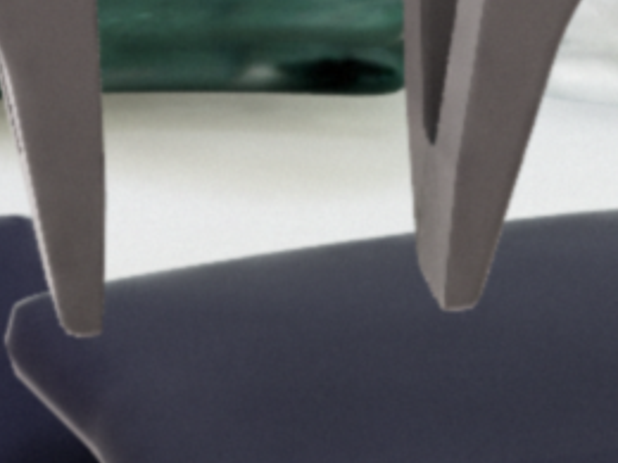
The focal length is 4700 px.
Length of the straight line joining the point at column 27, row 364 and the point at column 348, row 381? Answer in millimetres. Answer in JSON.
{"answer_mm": 59}
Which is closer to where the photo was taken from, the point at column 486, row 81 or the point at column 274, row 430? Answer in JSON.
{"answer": "point at column 486, row 81"}
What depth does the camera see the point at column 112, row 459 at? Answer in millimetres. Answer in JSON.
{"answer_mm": 658}
